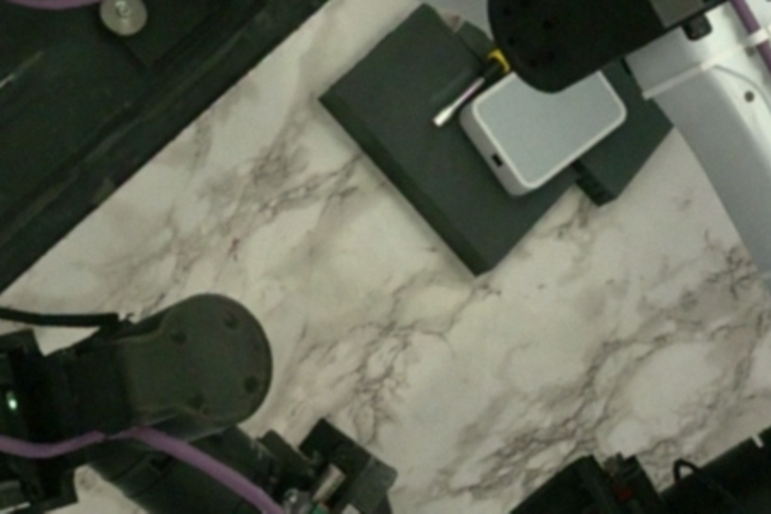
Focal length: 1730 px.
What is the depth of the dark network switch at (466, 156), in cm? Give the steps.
Actual size ≈ 15.8 cm
Edges: (371, 49), (530, 228)
Apparent size = sqrt((530 - 371)^2 + (228 - 49)^2) = 239 px
Distance = focal length * actual size / apparent size = 1730 * 15.8 / 239 = 114.4 cm
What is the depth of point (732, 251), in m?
1.239
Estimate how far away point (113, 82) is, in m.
1.082
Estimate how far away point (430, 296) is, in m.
1.129
